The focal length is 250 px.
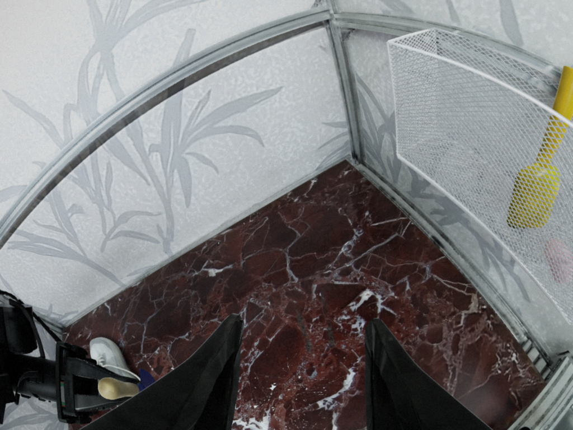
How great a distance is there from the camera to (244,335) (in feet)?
1.48

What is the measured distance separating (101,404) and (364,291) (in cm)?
44.2

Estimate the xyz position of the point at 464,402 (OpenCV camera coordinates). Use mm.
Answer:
(285, 300, 258)

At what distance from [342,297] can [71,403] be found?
45.3 cm

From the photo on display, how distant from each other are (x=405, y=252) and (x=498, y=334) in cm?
24.7

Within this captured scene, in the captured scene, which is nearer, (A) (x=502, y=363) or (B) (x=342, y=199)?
(A) (x=502, y=363)

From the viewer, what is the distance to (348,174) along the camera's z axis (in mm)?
625

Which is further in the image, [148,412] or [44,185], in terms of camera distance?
[44,185]

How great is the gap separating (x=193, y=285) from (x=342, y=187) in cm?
42.5

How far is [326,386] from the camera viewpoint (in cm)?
35.4

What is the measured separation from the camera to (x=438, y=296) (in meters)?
0.39

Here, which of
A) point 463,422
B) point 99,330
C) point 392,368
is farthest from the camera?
point 99,330

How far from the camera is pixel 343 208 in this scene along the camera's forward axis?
22.33 inches

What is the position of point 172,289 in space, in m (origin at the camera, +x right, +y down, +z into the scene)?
(-0.281, 0.183, 0.567)

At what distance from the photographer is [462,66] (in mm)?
156

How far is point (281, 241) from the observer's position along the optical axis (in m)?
0.56

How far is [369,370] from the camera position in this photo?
0.08 metres
